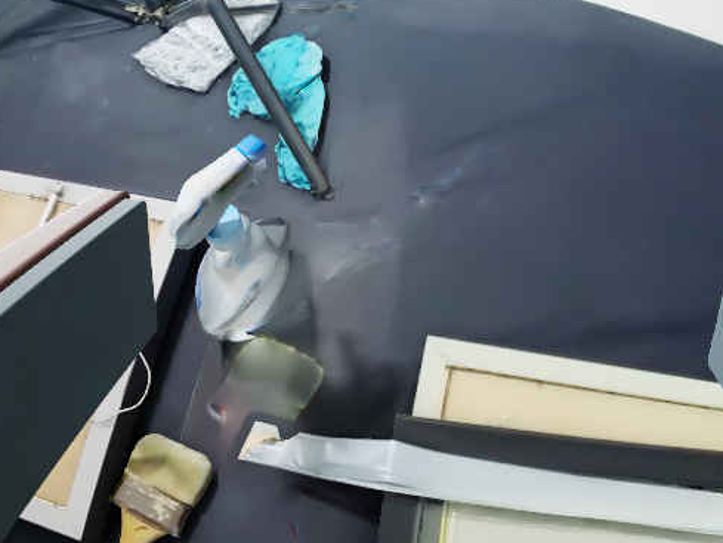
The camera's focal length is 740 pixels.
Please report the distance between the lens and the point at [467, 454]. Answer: 55.9 centimetres
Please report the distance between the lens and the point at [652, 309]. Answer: 62.0 centimetres
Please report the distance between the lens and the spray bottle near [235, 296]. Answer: 57.8 centimetres
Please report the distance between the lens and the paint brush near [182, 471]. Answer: 57.5 centimetres
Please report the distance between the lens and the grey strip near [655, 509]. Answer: 52.5 centimetres
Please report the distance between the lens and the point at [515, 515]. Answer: 54.2 centimetres
